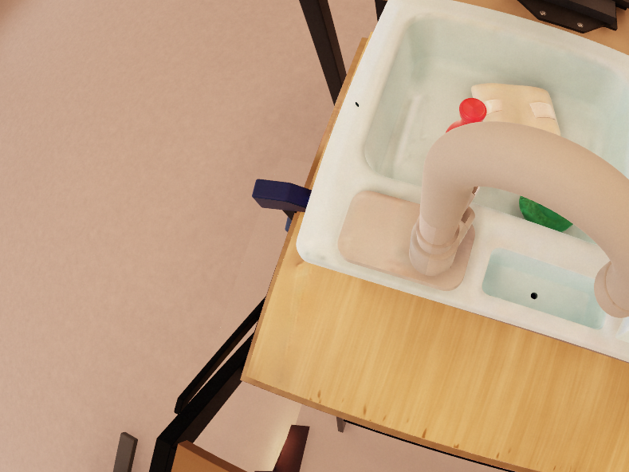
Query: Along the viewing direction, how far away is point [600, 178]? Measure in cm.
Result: Around 8cm
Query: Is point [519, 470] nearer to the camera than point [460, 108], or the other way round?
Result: Point [460, 108]
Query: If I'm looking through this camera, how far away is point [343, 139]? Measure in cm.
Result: Around 31cm
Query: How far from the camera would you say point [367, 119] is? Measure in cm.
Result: Around 31cm
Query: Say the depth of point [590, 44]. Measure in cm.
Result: Around 29cm
